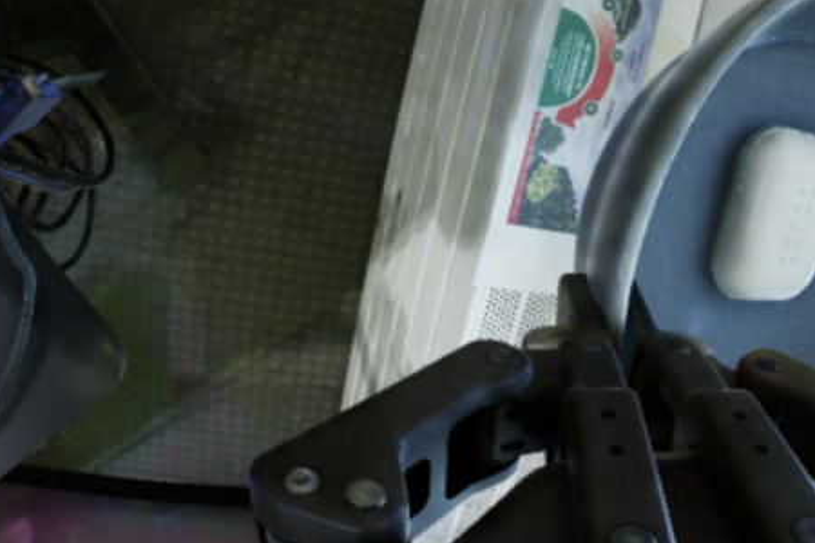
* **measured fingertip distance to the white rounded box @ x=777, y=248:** 2.9 inches.
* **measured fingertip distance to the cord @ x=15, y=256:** 10.2 inches.
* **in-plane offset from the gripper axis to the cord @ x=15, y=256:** Left: 9.8 inches and down: 0.7 inches.
